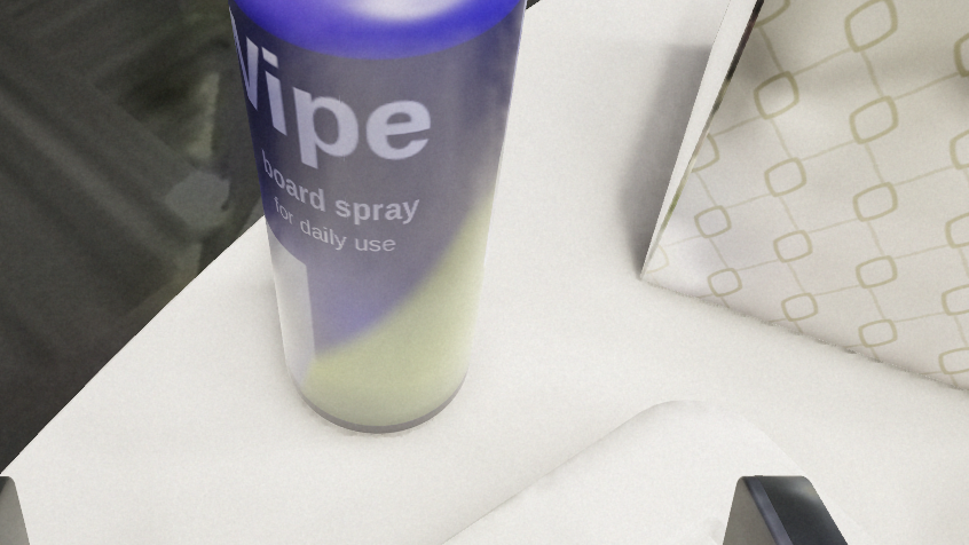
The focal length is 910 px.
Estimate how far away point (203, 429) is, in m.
0.238
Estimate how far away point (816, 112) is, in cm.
19.8
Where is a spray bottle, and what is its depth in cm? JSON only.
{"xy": [343, 77], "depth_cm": 13.7}
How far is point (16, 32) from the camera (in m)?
1.422
